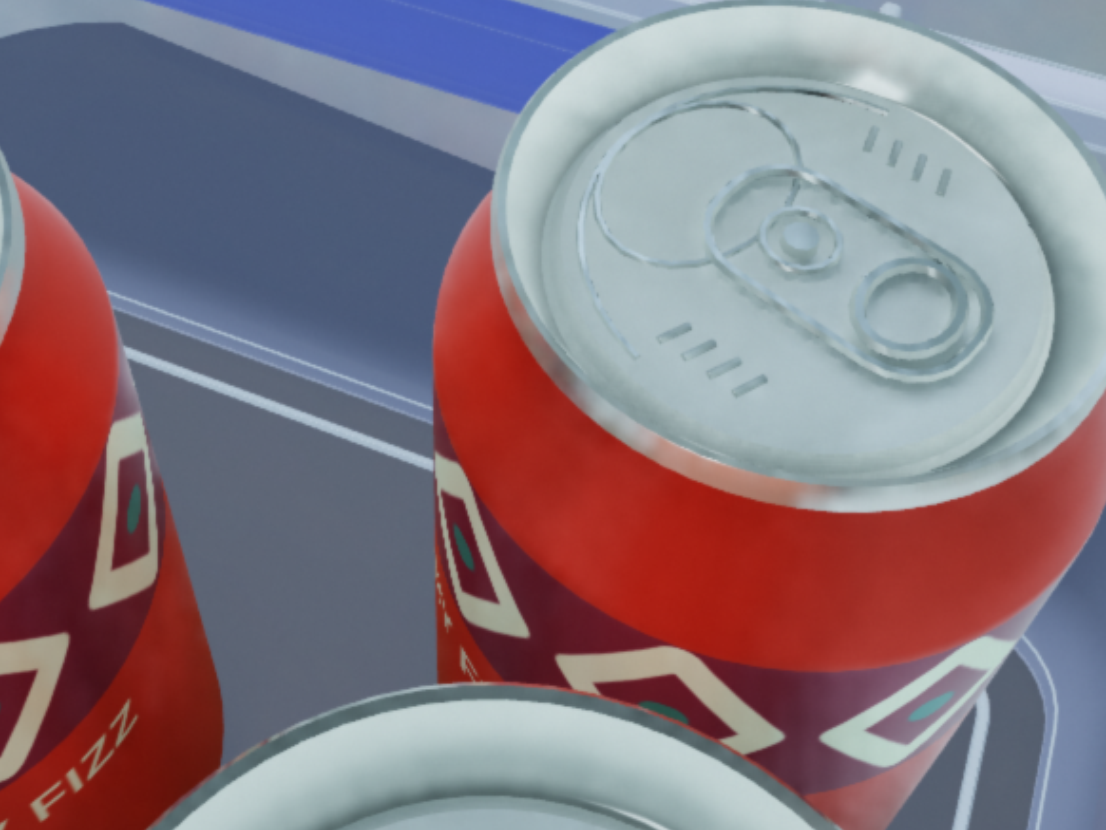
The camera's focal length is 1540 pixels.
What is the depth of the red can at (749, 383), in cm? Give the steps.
Physical span ≈ 6.1 cm
Endpoints: (448, 264), (1098, 521)
Span in pixels = √((1098 - 448)² + (521 - 264)²) = 699 px
Distance = focal length · physical span / span in pixels = 1540 · 6.1 / 699 = 13.4 cm
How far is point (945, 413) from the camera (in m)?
0.125
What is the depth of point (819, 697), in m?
0.132
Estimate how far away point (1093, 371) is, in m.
0.122
